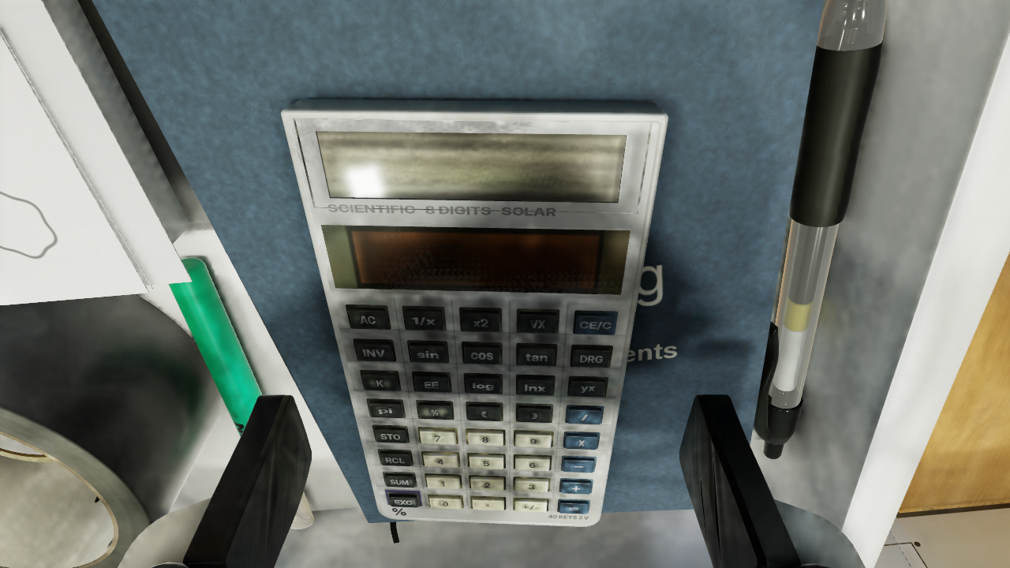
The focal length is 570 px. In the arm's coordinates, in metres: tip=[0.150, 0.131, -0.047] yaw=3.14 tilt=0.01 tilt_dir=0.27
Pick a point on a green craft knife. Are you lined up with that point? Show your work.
Green craft knife: pixel (215, 323)
Where the gripper would land: (495, 374)
Error right in the image ≈ -0.087 m
Error up in the image ≈ -0.011 m, ignoring height (the point only appears above the landing spot because of the viewpoint)
Image right, in the arm's axes = (cos(yaw), sin(yaw)) = (cos(3.14), sin(3.14)) = (-1.000, 0.002)
Image up, in the arm's axes = (-sin(yaw), cos(yaw)) = (-0.002, -1.000)
Move = error right * image right + error up * image up = -0.087 * (-1.000, 0.002) + (-0.011) * (-0.002, -1.000) = (0.087, 0.011) m
New position = tip + move = (0.150, 0.131) + (0.087, 0.011) = (0.237, 0.142) m
Length of the move = sqrt(0.087^2 + 0.011^2) = 0.088 m
Lined up (within 0.02 m)? 0.088 >= 0.02, so no
